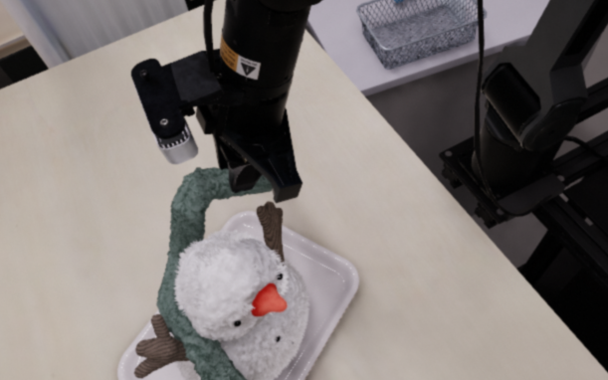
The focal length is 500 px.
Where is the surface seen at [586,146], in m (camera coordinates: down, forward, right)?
(-0.056, 0.643, 0.367)

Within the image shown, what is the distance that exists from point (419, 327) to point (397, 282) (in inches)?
2.39

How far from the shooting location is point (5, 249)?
0.695m

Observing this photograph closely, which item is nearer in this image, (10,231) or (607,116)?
(10,231)

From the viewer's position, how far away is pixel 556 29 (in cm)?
45.0

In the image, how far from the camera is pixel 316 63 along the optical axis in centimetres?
83.5

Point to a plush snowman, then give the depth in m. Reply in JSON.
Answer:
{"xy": [213, 284], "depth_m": 0.434}

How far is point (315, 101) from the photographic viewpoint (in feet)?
2.586

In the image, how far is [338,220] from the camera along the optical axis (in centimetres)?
66.9

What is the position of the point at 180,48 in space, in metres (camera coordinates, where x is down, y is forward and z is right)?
(-0.254, 0.888, -0.221)

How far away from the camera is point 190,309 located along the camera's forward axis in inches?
17.68

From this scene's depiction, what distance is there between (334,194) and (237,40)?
384 mm

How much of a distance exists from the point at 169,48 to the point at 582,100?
0.676 metres

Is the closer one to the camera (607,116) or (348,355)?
(348,355)

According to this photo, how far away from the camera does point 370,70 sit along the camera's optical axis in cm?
87.0

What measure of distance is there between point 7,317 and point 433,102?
784 mm

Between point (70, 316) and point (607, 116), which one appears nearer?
point (70, 316)

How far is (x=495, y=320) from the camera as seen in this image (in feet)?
1.897
